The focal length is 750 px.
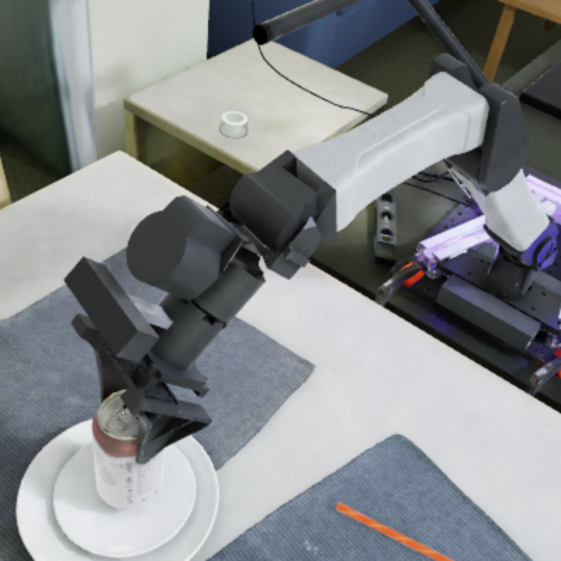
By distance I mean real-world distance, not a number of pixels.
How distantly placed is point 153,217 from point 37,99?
179.2 centimetres

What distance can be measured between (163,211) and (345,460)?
1.349ft

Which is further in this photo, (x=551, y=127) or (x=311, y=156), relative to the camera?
(x=551, y=127)

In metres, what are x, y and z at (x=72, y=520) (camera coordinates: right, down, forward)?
(-0.202, 0.234, 0.741)

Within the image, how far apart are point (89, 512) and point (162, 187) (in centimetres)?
56.4

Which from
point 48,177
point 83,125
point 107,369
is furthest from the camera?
point 48,177

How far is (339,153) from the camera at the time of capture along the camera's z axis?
633 millimetres

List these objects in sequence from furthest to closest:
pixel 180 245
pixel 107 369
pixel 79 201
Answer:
pixel 79 201, pixel 107 369, pixel 180 245

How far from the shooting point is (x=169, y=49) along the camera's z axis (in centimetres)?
230.1

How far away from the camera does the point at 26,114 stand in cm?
226.5

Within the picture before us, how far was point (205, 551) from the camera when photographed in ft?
2.467

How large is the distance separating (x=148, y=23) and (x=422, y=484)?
1726mm

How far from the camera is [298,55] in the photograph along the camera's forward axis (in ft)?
7.710

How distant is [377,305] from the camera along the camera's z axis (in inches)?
40.97

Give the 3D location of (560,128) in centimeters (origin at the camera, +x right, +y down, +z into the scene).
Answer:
(57.7, -31.3, 152.4)

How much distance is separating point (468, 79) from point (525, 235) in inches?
10.75

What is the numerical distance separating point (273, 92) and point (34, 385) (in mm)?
1473

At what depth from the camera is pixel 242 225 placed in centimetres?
66.5

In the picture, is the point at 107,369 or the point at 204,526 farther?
the point at 204,526

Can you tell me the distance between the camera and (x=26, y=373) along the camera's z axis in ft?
2.893

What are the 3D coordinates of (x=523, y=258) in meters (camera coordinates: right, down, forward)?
(0.312, -0.029, 0.951)

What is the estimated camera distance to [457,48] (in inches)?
58.24

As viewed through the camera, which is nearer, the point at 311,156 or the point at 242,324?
the point at 311,156
